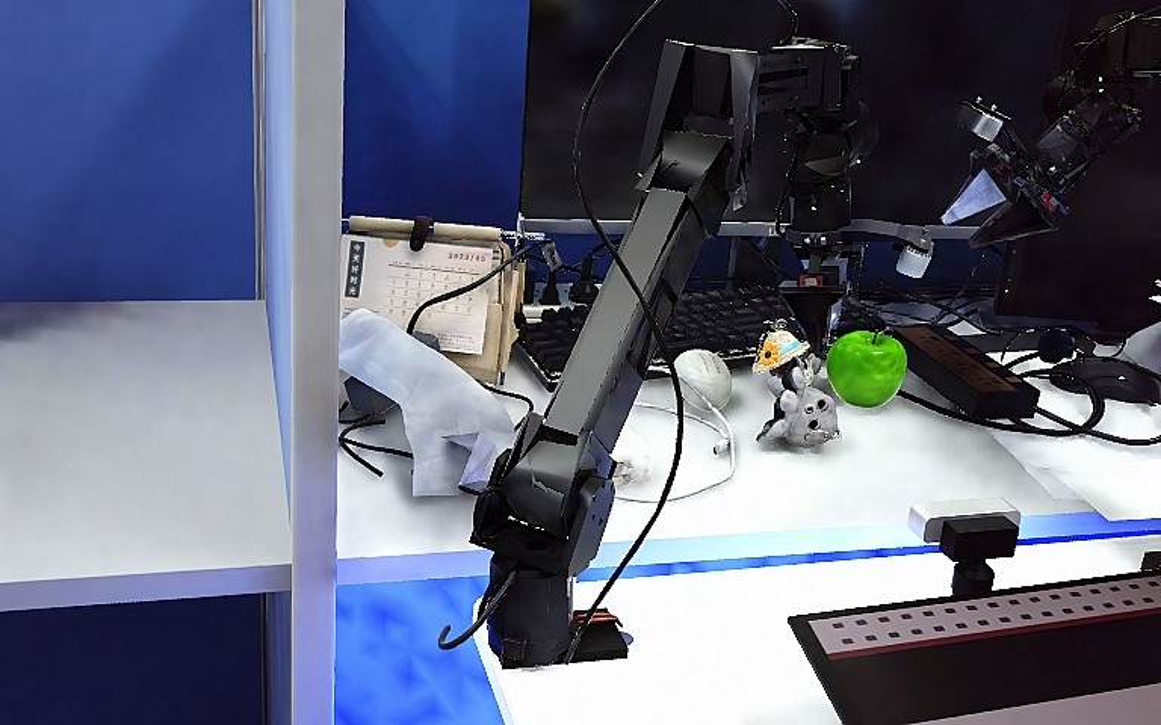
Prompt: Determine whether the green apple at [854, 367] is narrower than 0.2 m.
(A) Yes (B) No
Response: A

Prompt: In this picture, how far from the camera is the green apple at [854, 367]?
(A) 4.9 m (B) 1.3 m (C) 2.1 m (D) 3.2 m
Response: B

